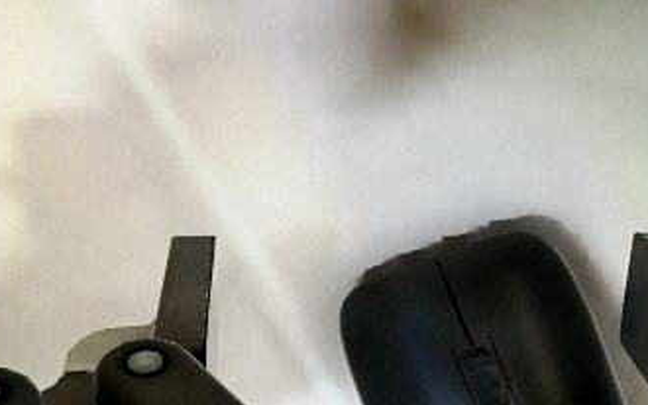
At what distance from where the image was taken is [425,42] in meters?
0.23

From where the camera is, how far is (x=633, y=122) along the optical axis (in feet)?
0.77

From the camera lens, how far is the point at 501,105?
0.23 metres

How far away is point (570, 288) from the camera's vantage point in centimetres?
23.5

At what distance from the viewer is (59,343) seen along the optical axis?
250 mm

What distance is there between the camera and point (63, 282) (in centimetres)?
24.3

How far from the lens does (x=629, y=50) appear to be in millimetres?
229

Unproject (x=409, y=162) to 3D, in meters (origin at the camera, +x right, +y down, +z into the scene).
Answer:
(0.021, -0.010, 0.236)

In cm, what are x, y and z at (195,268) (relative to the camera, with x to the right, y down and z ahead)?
(-2.0, 1.0, 14.6)

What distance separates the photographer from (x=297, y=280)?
0.808 ft

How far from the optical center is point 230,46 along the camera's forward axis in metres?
0.22

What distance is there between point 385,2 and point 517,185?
0.06m

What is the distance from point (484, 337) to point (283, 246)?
2.15 inches

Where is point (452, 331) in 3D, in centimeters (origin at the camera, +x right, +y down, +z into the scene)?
(3.1, 3.1, 22.9)
